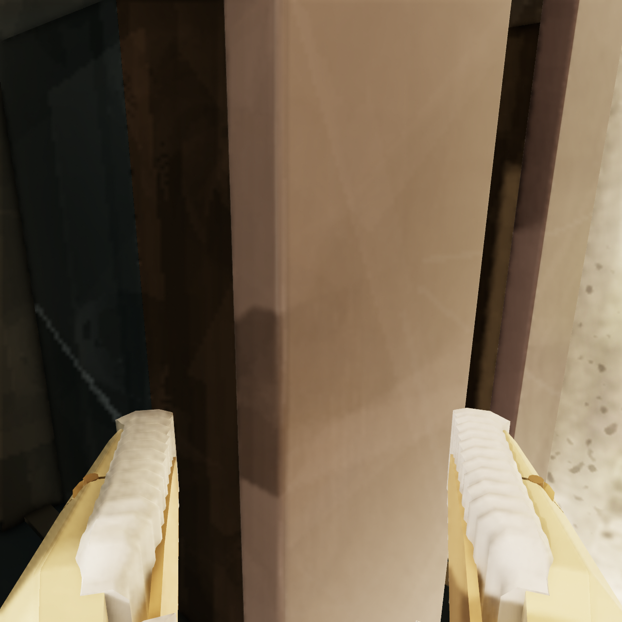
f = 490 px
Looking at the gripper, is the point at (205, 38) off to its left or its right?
Left.
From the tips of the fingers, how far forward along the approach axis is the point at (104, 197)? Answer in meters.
0.257 meters.
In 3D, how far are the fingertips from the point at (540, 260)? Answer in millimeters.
212 millimeters.
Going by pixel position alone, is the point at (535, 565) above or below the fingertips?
Below.
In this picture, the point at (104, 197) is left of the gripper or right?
Left.
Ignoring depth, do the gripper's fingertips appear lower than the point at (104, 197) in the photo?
Yes.
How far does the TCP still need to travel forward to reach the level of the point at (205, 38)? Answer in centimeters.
16.8 centimeters.
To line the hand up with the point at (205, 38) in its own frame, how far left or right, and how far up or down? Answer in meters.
0.062 meters left / 0.162 meters up.
